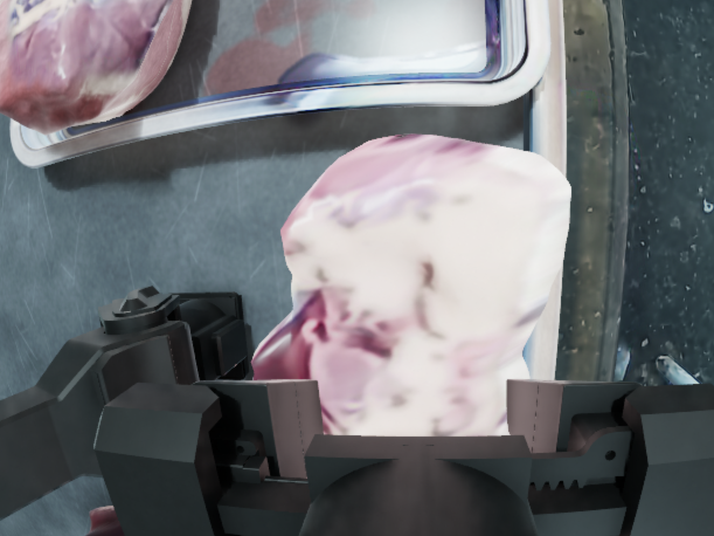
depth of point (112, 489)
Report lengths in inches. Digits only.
4.3
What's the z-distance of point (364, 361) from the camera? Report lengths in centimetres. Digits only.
17.0
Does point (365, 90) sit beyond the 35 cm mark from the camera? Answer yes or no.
No
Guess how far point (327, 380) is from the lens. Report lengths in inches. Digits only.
6.6
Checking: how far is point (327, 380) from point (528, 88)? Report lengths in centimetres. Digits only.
18.8
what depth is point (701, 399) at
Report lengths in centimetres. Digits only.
9.5
